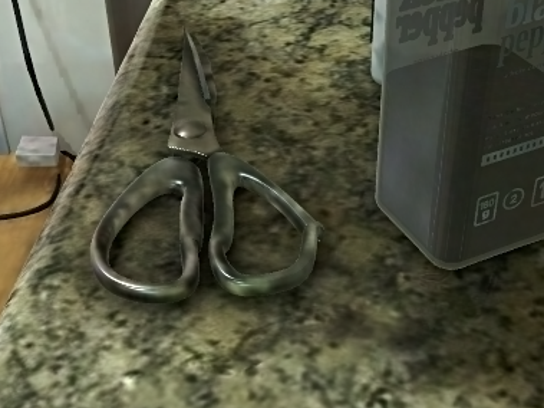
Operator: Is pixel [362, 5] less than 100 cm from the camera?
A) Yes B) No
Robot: A) Yes
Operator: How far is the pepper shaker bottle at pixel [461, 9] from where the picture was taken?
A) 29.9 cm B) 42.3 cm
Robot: A) 29.9 cm
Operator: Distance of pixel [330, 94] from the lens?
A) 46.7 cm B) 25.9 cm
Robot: A) 46.7 cm
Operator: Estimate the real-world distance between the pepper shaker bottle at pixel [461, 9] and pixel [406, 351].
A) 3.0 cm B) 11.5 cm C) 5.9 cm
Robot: B) 11.5 cm
